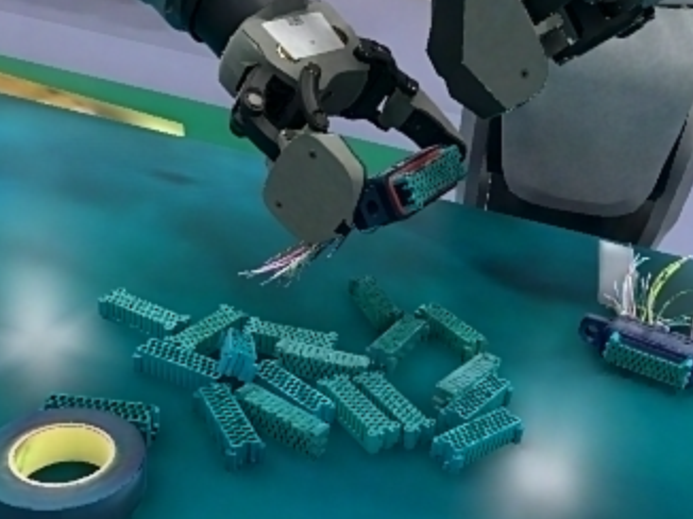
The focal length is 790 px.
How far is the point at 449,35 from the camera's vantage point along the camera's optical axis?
1.150 feet

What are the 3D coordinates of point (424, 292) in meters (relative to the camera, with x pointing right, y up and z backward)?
(0.055, -0.023, -0.540)

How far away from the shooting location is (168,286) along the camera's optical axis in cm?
50.6

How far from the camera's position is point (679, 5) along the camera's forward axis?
25.50 inches

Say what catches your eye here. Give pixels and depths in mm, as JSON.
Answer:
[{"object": "teal insert", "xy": [237, 451], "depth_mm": 356}, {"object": "electrical connector", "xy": [390, 198], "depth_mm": 394}]

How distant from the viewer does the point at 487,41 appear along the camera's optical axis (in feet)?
1.118

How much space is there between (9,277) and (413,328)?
0.242 meters

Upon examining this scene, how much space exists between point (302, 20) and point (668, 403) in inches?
11.78

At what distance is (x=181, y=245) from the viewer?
559 millimetres

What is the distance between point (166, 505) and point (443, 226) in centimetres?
37.5

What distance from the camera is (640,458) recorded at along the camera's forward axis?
399 millimetres

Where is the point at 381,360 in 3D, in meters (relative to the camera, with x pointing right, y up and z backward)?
(0.021, -0.058, -0.447)

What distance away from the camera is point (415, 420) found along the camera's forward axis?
0.387m

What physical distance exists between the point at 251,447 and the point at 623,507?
0.586 ft

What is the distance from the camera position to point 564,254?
0.632 metres
